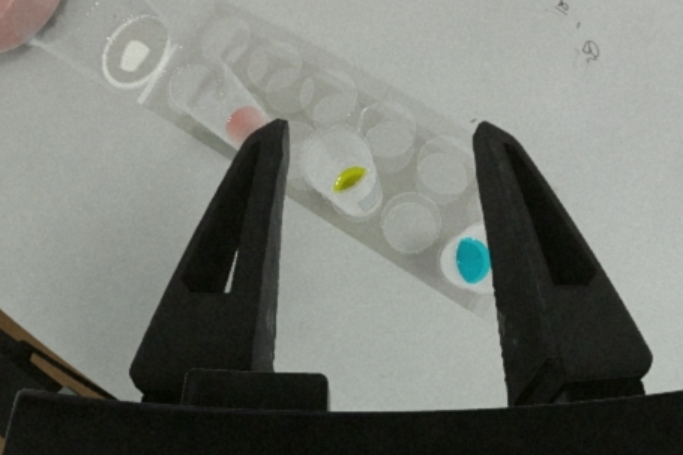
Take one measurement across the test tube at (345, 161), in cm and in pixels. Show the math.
Actual size ≈ 3.0 cm
Edge pixels: (323, 194), (364, 135)
Size in pixels = √((364 - 323)² + (194 - 135)²) = 72 px
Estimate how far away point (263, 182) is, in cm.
9.6
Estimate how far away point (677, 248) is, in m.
0.309
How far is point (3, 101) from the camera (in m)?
0.349
